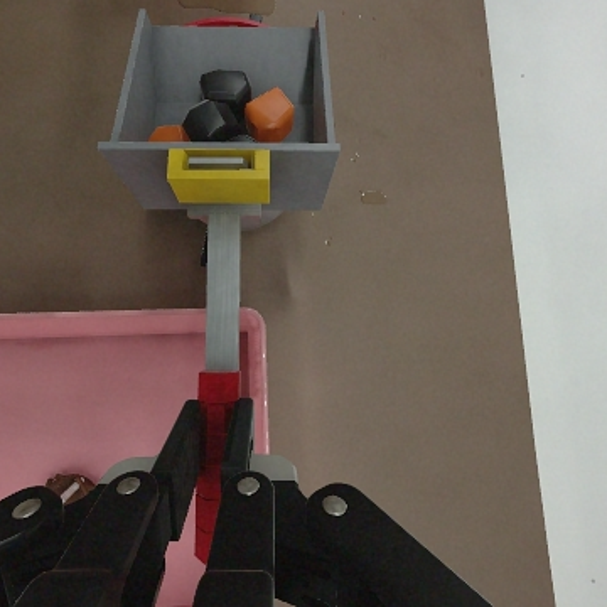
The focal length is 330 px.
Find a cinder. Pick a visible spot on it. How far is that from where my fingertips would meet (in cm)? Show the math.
Where the fingertips would meet: at (220, 424), depth ≈ 11.9 cm
Cinder: at (265, 118), depth ≈ 14.1 cm
Ahead = object depth − fingertip depth = 14.1 − 11.9 = 2.2 cm
Right of the fingertips ≈ 1.6 cm
Down from the fingertips ≈ -12.3 cm
Total distance = √(ahead² + right² + down²) = √(2.2² + 1.6² + (-12.3)²) = 12.6 cm
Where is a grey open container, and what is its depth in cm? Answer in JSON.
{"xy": [154, 105], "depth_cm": 15.6}
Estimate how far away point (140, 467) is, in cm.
8.6
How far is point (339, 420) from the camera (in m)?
0.286
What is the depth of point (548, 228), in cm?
31.9
